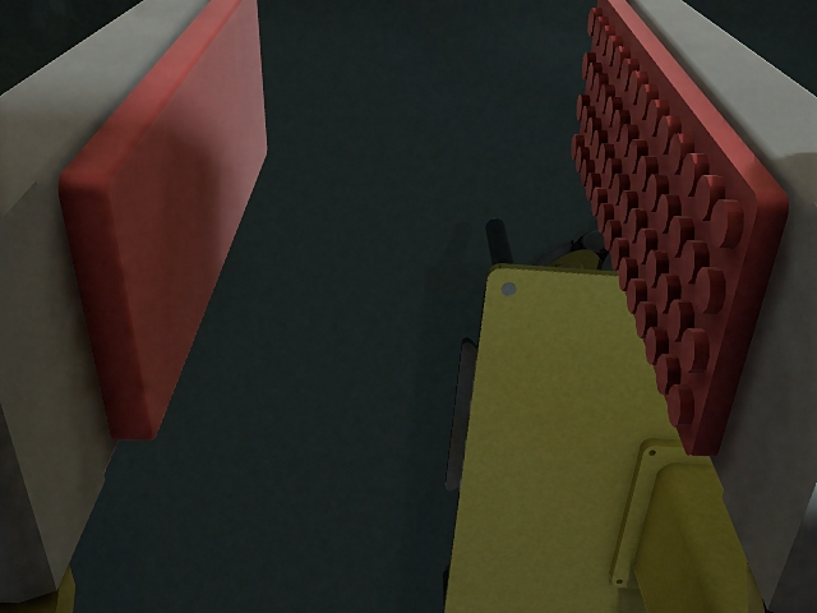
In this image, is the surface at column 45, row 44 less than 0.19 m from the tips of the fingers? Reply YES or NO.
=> NO
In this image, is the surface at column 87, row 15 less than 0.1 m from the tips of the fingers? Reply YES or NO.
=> NO
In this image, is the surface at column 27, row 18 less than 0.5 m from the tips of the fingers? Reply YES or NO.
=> YES
